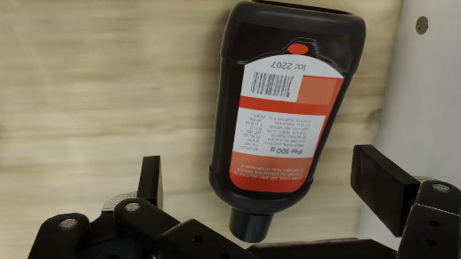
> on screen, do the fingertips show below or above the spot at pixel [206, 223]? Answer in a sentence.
In the picture, the fingertips are above the spot at pixel [206, 223].
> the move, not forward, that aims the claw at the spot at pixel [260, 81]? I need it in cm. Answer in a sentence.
1.1 cm to the right and 2.9 cm up should do it.
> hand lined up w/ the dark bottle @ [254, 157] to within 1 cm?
nope
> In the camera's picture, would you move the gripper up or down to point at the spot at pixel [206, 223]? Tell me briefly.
In the picture, down.
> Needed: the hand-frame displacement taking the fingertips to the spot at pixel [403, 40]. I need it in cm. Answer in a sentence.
Shift 10.2 cm to the right, 4.9 cm up and 5.5 cm forward.
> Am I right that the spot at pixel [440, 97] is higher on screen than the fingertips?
Yep.
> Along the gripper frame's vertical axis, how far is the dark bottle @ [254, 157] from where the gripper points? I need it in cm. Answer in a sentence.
The up/down move of the end effector in its own frame that lines it up with the dark bottle @ [254, 157] is 1.9 cm down.
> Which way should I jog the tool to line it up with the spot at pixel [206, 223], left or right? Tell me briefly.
Easy: left.
